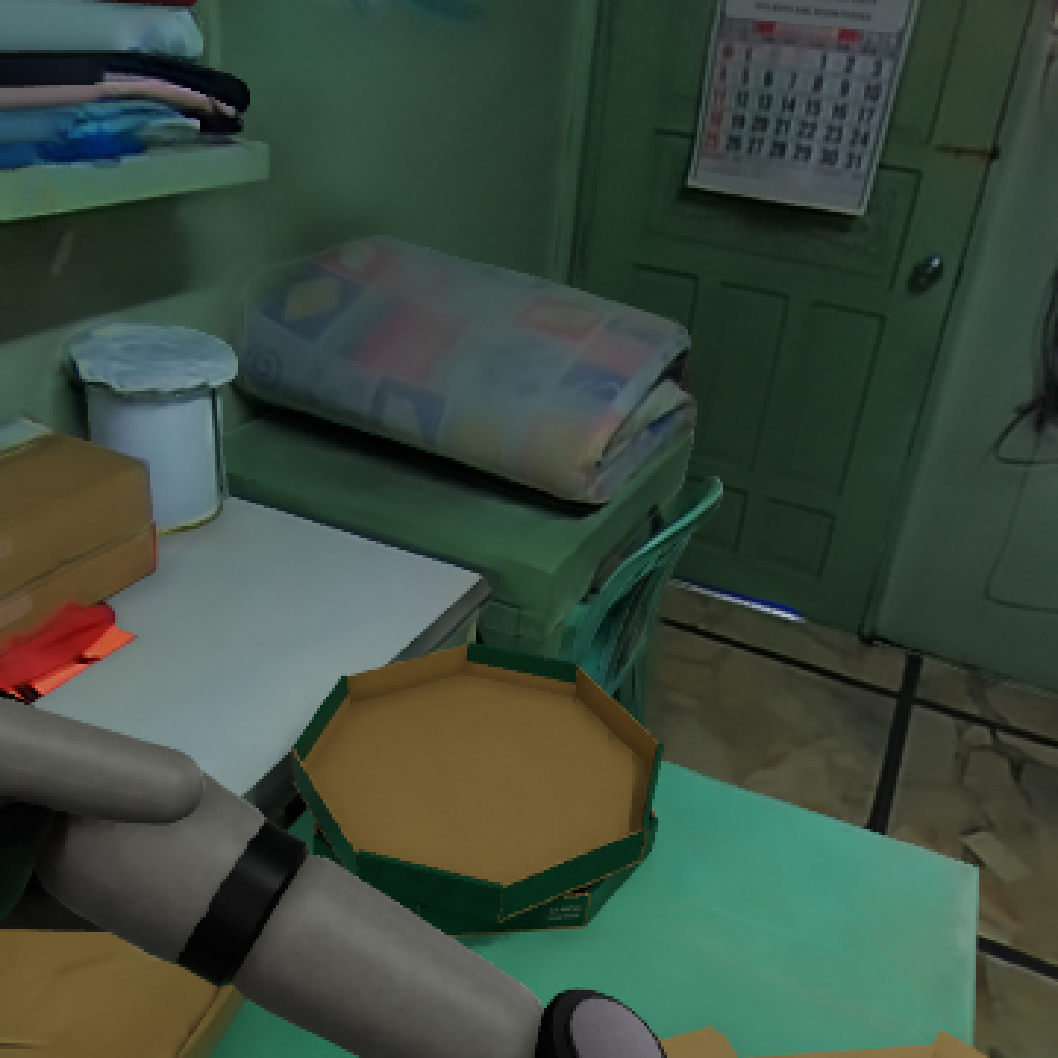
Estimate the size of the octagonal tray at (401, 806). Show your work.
True size ~ 33.0 cm
Edges: (297, 743), (648, 816)
Size in pixels = sqrt((648 - 297)**2 + (816 - 743)**2) = 359 px
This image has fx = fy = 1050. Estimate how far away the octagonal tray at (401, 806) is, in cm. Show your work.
Distance from the camera = focal length * true size / size in pixels = 1050 * 33.0 / 359 = 96.5 cm
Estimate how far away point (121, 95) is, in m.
1.072
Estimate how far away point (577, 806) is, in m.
0.967
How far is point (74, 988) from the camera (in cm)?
77.5
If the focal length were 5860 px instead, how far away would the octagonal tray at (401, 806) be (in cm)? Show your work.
Distance from the camera = focal length * true size / size in pixels = 5860 * 33.0 / 359 = 538.7 cm
